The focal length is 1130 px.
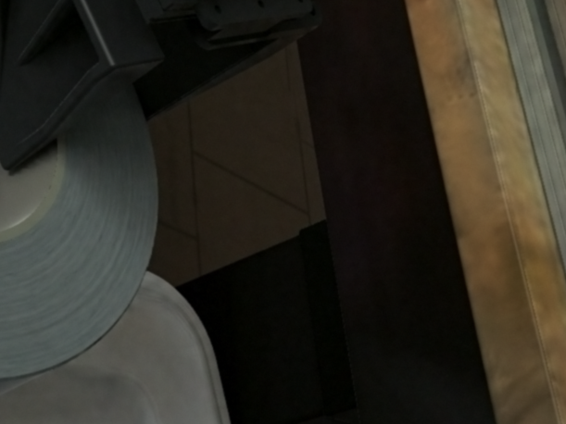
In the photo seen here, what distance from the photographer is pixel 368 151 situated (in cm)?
53.7

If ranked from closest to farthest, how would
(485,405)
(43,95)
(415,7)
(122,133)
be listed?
(43,95) → (122,133) → (485,405) → (415,7)

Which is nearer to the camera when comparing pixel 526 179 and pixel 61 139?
pixel 61 139

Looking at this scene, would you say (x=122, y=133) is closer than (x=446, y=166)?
Yes

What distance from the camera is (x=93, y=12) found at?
0.932 feet

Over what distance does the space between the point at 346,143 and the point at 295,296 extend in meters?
0.077

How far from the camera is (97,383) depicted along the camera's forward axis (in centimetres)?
42.3

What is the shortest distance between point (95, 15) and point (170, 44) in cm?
7.7

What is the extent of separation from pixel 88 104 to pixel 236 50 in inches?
2.36

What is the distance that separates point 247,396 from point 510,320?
0.147 metres

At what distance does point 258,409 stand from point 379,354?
0.238ft

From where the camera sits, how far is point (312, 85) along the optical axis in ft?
1.869

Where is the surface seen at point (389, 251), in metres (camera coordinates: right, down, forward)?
(0.048, 0.018, 0.514)

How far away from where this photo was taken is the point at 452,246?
1.624 ft

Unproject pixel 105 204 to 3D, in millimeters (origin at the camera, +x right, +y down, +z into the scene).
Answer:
(-54, -2, 339)

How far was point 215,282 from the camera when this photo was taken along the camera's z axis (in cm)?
58.1

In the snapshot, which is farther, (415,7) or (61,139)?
(415,7)

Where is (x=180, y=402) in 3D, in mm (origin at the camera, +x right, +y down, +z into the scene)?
(-41, 77, 454)

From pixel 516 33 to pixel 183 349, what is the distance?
0.217 m

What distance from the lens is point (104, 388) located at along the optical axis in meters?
0.426

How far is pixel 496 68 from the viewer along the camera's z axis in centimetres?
52.2

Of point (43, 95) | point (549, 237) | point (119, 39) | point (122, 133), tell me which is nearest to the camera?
point (119, 39)

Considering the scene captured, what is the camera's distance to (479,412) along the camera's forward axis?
18.33 inches
